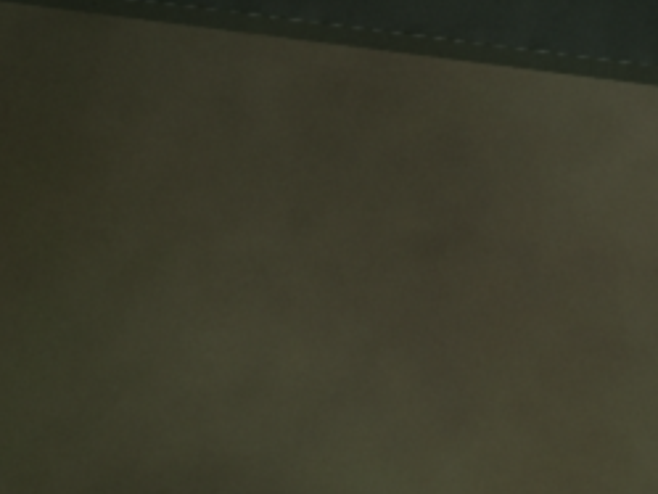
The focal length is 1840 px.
1. Along the viewing direction, how far away is the spot at 619,48?
about 38.5 inches
2. Along the viewing direction, how far away is the spot at 516,22?
about 38.6 inches
3. Along the viewing direction, how far away is the spot at 408,40?
about 38.9 inches
4. Along the viewing direction, how far away is the spot at 537,1?
about 38.7 inches
5. Along the viewing direction, how far away is the spot at 566,62?
about 38.8 inches
6. Along the viewing direction, how far away is the spot at 315,33?
about 39.2 inches
